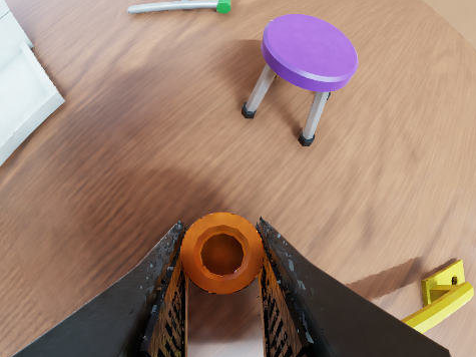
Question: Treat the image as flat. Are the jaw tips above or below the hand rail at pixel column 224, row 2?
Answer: Below

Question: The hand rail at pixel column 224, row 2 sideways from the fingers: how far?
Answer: 0.5 cm to the right

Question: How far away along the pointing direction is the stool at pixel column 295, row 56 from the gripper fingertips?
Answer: Approx. 3.6 cm

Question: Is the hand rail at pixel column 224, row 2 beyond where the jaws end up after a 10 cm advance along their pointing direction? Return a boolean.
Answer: True

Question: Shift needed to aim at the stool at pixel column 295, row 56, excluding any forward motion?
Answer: 3.1 cm to the right / 6.2 cm up

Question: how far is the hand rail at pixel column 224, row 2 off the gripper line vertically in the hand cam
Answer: 9.7 cm up

